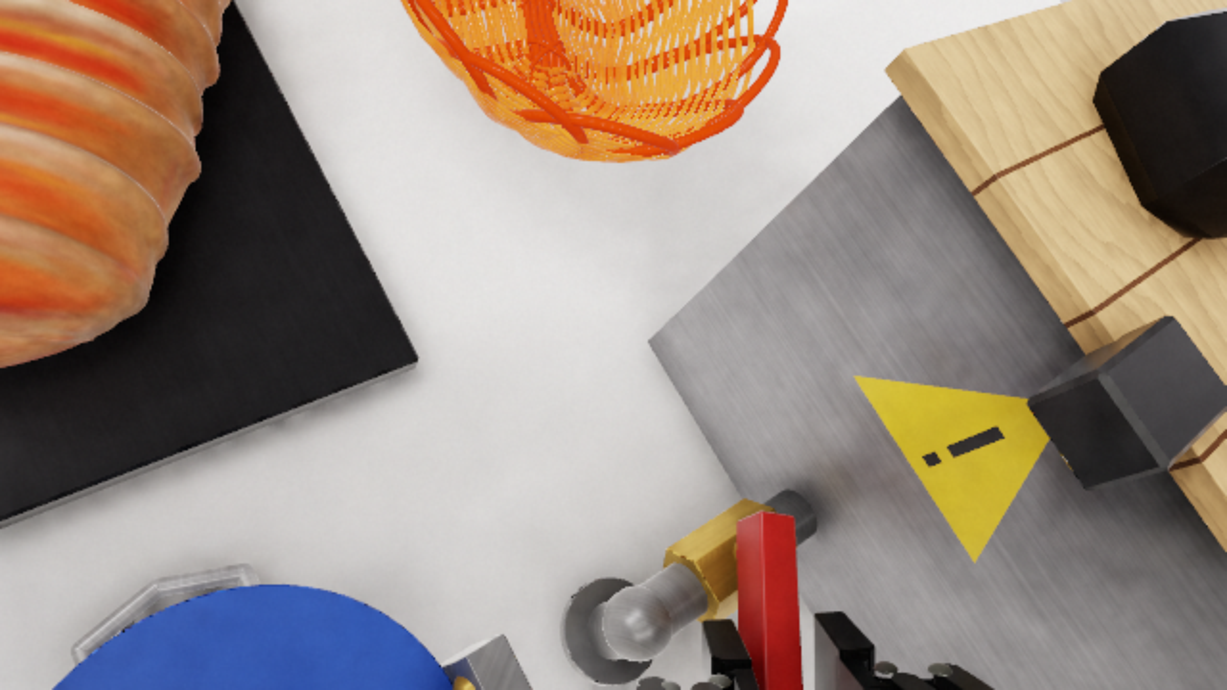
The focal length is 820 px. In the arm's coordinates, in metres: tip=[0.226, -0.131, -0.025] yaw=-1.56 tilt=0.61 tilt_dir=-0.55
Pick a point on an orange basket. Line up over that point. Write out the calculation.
Orange basket: pixel (545, 117)
Spot straight below the gripper: (766, 655)
Offset right in the image ≈ -0.056 m
Offset up in the image ≈ 0.130 m
Image right, in the arm's axes = (cos(yaw), sin(yaw)) = (cos(-1.56), sin(-1.56)) = (0.011, -1.000)
Image up, in the arm's axes = (-sin(yaw), cos(yaw)) = (1.000, 0.011)
Move = offset right · image right + offset up · image up = -0.056 · (0.011, -1.000) + 0.130 · (1.000, 0.011) = (0.129, 0.057) m
Target = tip + move = (0.226, -0.131) + (0.129, 0.057) = (0.355, -0.074) m
Length of the move = √(0.129² + 0.057²) = 0.141 m
Lined up to begin with (within 0.02 m)? 0.141 ≥ 0.02, so no
